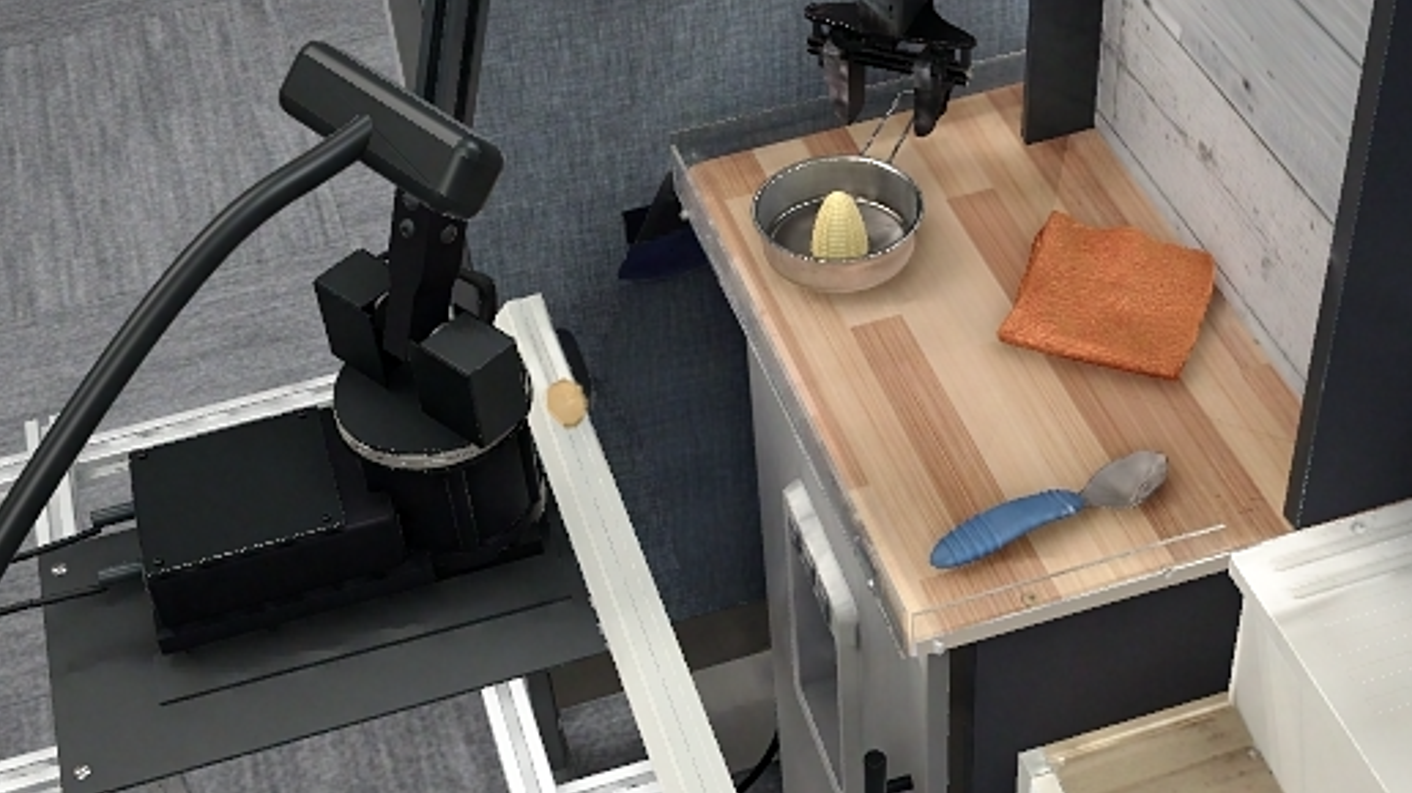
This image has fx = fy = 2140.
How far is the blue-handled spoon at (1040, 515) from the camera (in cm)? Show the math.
Physical size ≈ 13.1 cm
Endpoints: (930, 558), (1168, 466)
Size in the image = √((1168 − 930)² + (558 − 466)²) = 255 px
Depth = focal length × physical size ÷ size in the image = 2140 × 13.1 ÷ 255 = 109.9 cm
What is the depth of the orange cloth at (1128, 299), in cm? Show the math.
Physical size ≈ 9.9 cm
Endpoints: (1024, 273), (1203, 318)
Size in the image = √((1203 − 1024)² + (318 − 273)²) = 185 px
Depth = focal length × physical size ÷ size in the image = 2140 × 9.9 ÷ 185 = 114.5 cm
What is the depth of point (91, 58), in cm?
246.7
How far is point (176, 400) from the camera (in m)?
2.04
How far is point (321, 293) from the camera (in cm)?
100.5
